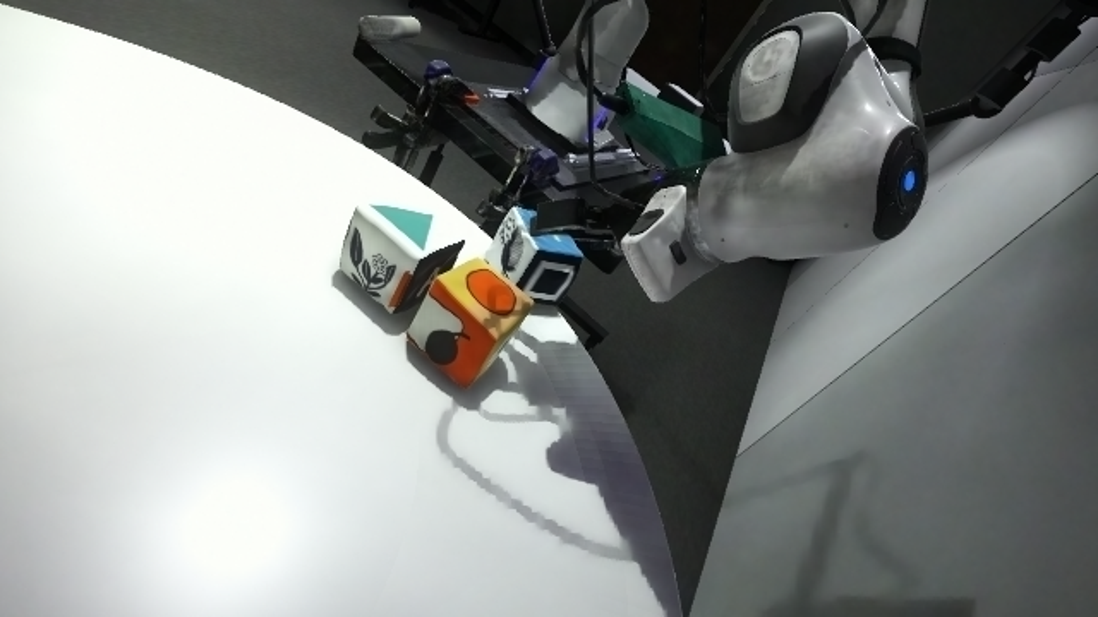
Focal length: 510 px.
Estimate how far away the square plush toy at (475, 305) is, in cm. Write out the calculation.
True size ≈ 10.3 cm
Opposite edges: (431, 361), (500, 275)
Size in pixels = √((500 - 431)² + (361 - 275)²) = 110 px
Depth = focal length · true size / size in pixels = 510 · 10.3 / 110 = 47.8 cm
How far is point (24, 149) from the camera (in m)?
0.41
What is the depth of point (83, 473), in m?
0.28
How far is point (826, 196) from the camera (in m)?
0.32
